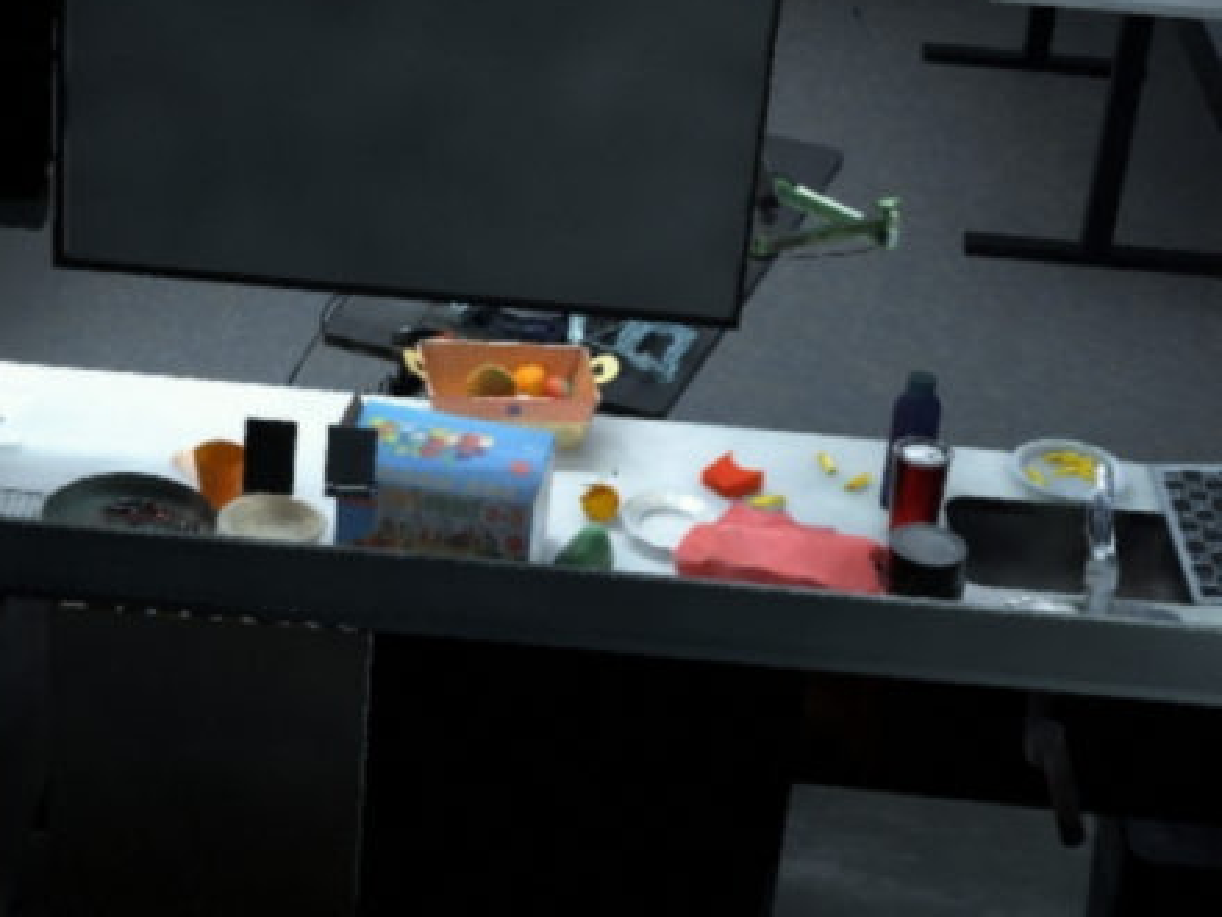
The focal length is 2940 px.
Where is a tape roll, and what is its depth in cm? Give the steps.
Location: (923, 565)
Edges: (886, 551), (963, 566)
Span in the image = √((963 - 886)² + (566 - 551)²) = 78 px
Actual span ≈ 11.0 cm
Depth = focal length × actual span / span in the image = 2940 × 11.0 / 78 = 414.6 cm
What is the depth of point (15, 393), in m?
4.592
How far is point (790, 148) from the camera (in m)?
5.788
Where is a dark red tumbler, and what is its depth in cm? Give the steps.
Location: (912, 482)
Edges: (889, 493), (943, 497)
Span in the image = √((943 - 889)² + (497 - 493)²) = 54 px
Actual span ≈ 8.1 cm
Depth = focal length × actual span / span in the image = 2940 × 8.1 / 54 = 441.0 cm
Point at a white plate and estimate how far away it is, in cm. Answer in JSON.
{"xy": [1034, 459], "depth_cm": 465.5}
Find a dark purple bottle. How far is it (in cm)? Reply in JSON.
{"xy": [915, 418], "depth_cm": 439.3}
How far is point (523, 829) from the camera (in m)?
4.307
